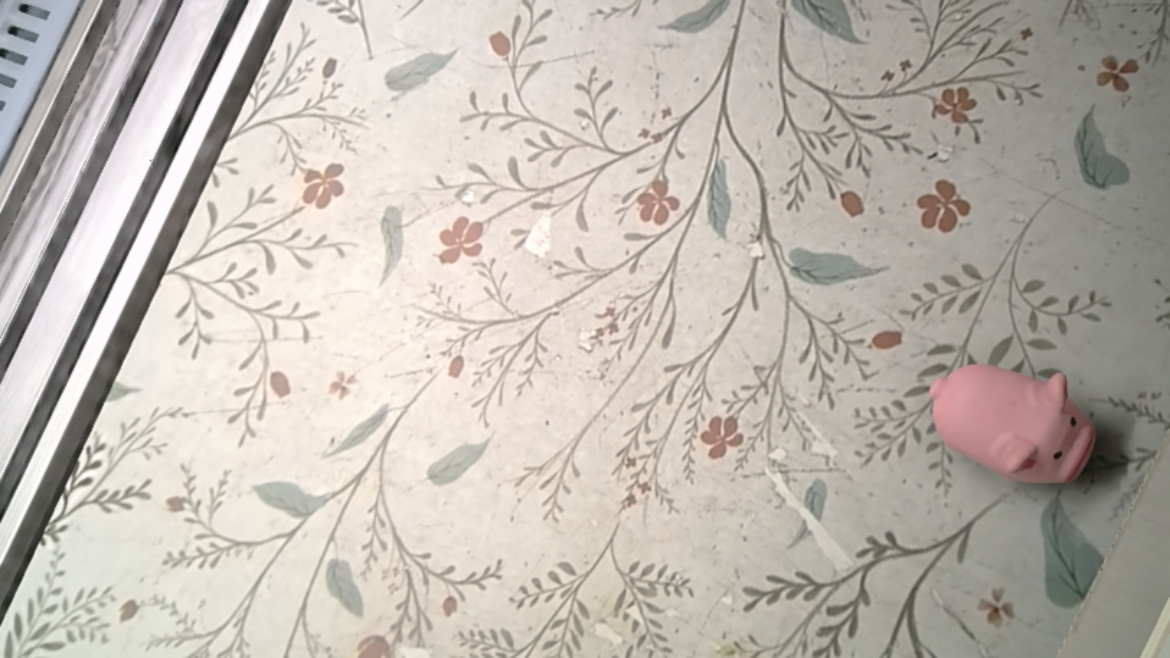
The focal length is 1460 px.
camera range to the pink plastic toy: 439 millimetres
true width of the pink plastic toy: 32 millimetres
